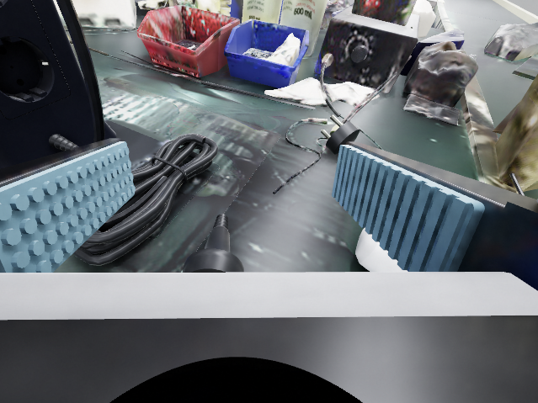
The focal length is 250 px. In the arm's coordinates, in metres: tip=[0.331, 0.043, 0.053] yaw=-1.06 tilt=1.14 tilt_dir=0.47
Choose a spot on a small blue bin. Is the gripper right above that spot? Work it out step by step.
Small blue bin: at (256, 34)
Where the gripper would land: (228, 237)
Gap right in the image ≈ 0.035 m
Gap up in the image ≈ 0.382 m
Image right, in the arm's axes = (cos(yaw), sin(yaw)) = (cos(-1.06), sin(-1.06)) = (0.489, -0.872)
Image up, in the arm's axes = (-sin(yaw), cos(yaw)) = (0.872, 0.489)
Move = gap right * image right + gap up * image up = 0.035 * (0.489, -0.872) + 0.382 * (0.872, 0.489) = (0.350, 0.156) m
Goal = tip + move = (0.331, 0.043) + (0.350, 0.156) = (0.681, 0.199) m
Distance to move = sqrt(0.350^2 + 0.156^2) = 0.383 m
Lined up (within 0.02 m)? 0.383 >= 0.02, so no
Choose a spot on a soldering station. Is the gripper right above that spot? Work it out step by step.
Soldering station: at (367, 53)
Where the gripper would land: (228, 237)
Gap right in the image ≈ 0.191 m
Gap up in the image ≈ 0.304 m
Image right, in the arm's axes = (cos(yaw), sin(yaw)) = (cos(-1.06), sin(-1.06)) = (0.489, -0.872)
Image up, in the arm's axes = (-sin(yaw), cos(yaw)) = (0.872, 0.489)
Move = gap right * image right + gap up * image up = 0.191 * (0.489, -0.872) + 0.304 * (0.872, 0.489) = (0.358, -0.018) m
Goal = tip + move = (0.331, 0.043) + (0.358, -0.018) = (0.689, 0.025) m
Distance to move = sqrt(0.358^2 + (-0.018)^2) = 0.358 m
Lined up (within 0.02 m)? 0.358 >= 0.02, so no
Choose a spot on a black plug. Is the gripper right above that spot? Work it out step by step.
Black plug: at (343, 132)
Where the gripper would land: (228, 237)
Gap right in the image ≈ 0.106 m
Gap up in the image ≈ 0.113 m
Image right, in the arm's axes = (cos(yaw), sin(yaw)) = (cos(-1.06), sin(-1.06)) = (0.489, -0.872)
Image up, in the arm's axes = (-sin(yaw), cos(yaw)) = (0.872, 0.489)
Move = gap right * image right + gap up * image up = 0.106 * (0.489, -0.872) + 0.113 * (0.872, 0.489) = (0.150, -0.037) m
Goal = tip + move = (0.331, 0.043) + (0.150, -0.037) = (0.481, 0.006) m
Distance to move = sqrt(0.150^2 + (-0.037)^2) = 0.154 m
Lined up (within 0.02 m)? 0.154 >= 0.02, so no
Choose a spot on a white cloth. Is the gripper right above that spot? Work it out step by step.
White cloth: at (299, 90)
Where the gripper would land: (228, 237)
Gap right in the image ≈ 0.091 m
Gap up in the image ≈ 0.247 m
Image right, in the arm's axes = (cos(yaw), sin(yaw)) = (cos(-1.06), sin(-1.06)) = (0.489, -0.872)
Image up, in the arm's axes = (-sin(yaw), cos(yaw)) = (0.872, 0.489)
Move = gap right * image right + gap up * image up = 0.091 * (0.489, -0.872) + 0.247 * (0.872, 0.489) = (0.260, 0.041) m
Goal = tip + move = (0.331, 0.043) + (0.260, 0.041) = (0.591, 0.084) m
Distance to move = sqrt(0.260^2 + 0.041^2) = 0.263 m
Lined up (within 0.02 m)? 0.263 >= 0.02, so no
